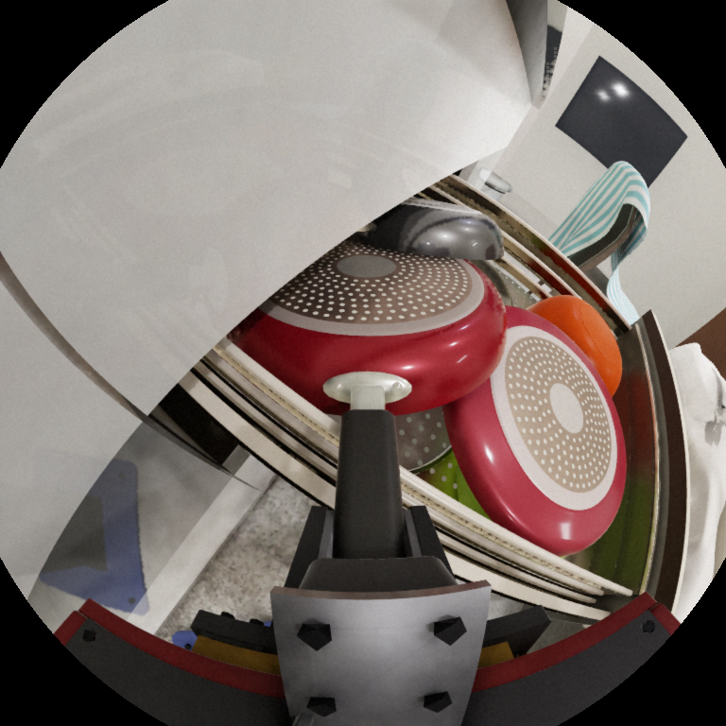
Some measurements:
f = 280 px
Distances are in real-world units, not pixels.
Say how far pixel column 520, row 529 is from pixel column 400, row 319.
~16.4 centimetres
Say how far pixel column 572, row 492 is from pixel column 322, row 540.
~20.1 centimetres
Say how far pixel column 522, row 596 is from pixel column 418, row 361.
~20.0 centimetres
